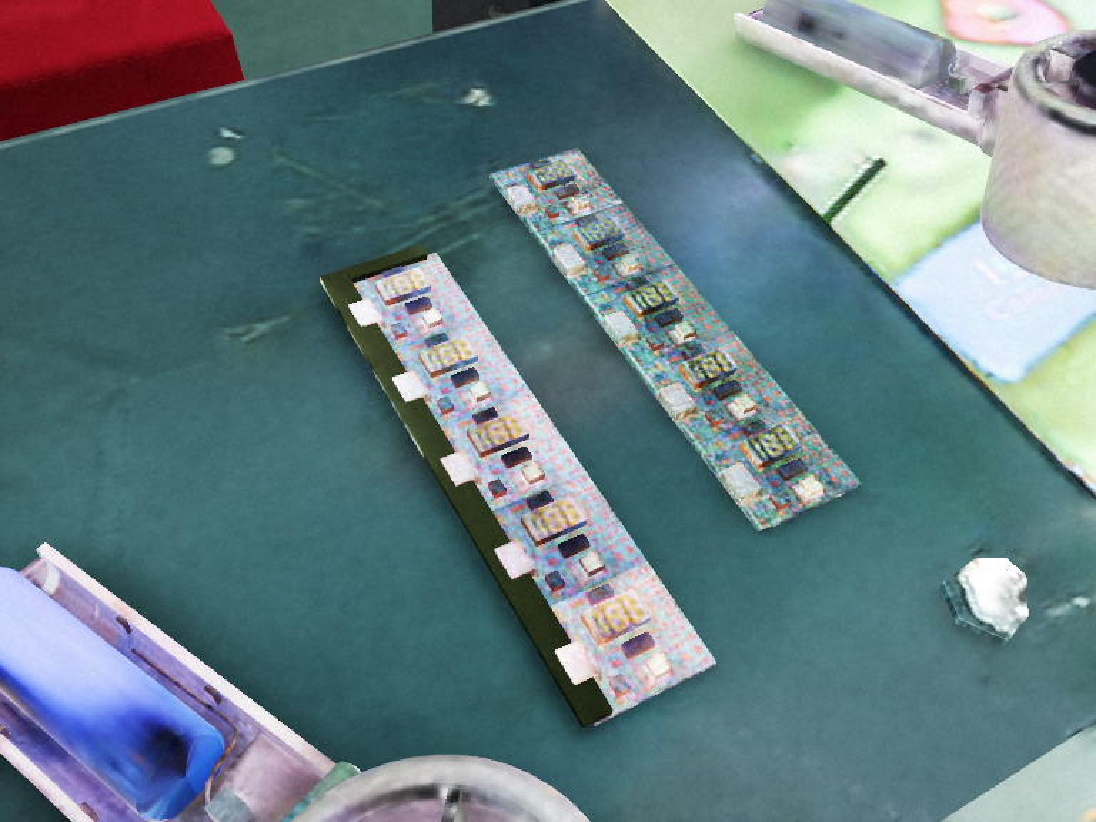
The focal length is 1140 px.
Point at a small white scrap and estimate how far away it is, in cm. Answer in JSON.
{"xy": [999, 608], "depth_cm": 25.9}
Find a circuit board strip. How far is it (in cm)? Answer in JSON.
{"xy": [588, 617], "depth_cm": 25.0}
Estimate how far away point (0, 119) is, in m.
0.809
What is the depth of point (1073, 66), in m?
0.306
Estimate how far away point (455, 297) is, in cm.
31.2
